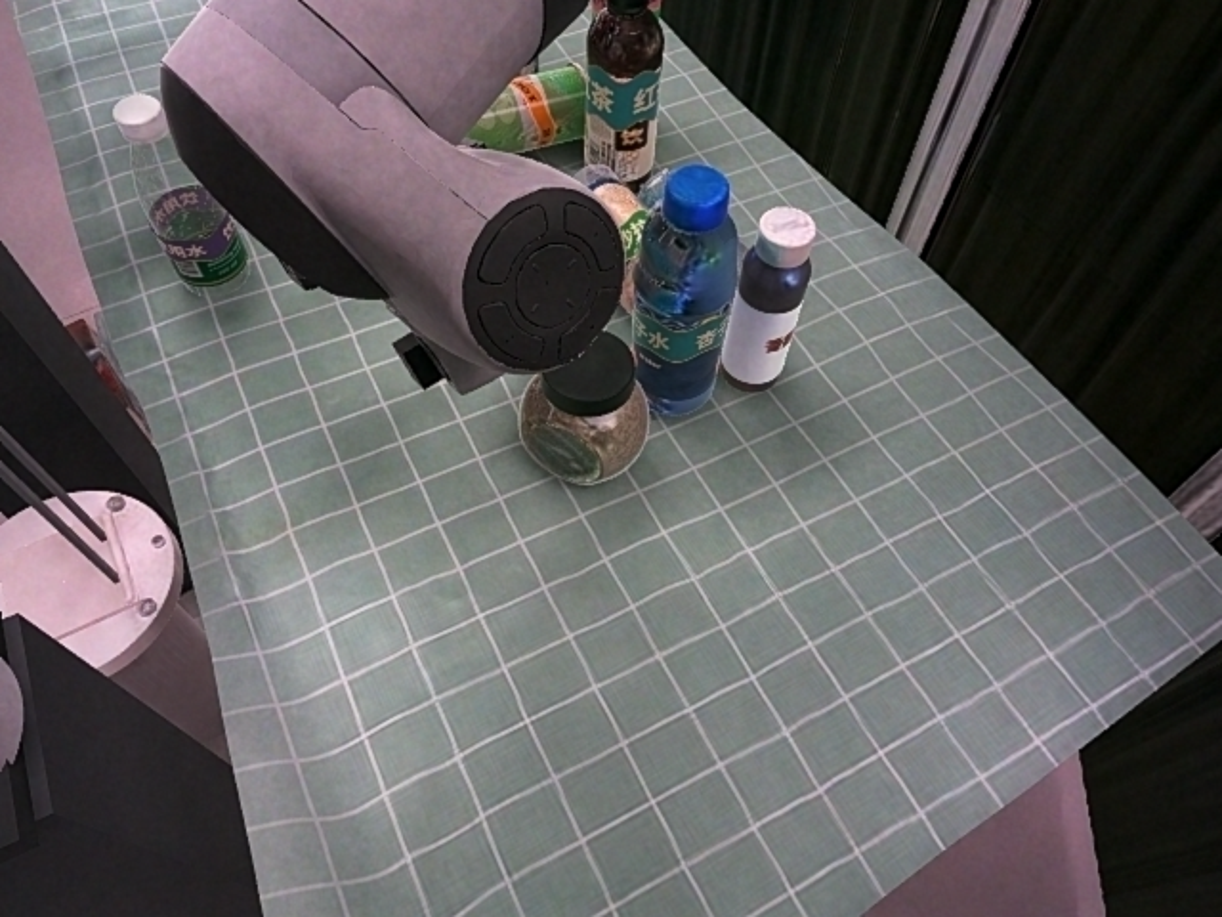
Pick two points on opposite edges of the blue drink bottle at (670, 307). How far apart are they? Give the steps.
Physical size ≈ 6.4 cm
Edges: (634, 302), (727, 317)
Size in the image = √((727 − 634)² + (317 − 302)²) = 94 px
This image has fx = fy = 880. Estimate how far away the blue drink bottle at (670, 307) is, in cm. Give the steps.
Distance from the camera = focal length × physical size ÷ size in the image = 880 × 6.4 ÷ 94 = 59.9 cm
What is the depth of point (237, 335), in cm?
70.8
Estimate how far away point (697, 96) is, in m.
0.895
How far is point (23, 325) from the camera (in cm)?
85.9
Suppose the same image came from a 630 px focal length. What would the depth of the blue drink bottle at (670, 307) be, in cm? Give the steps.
Distance from the camera = focal length × physical size ÷ size in the image = 630 × 6.4 ÷ 94 = 42.9 cm
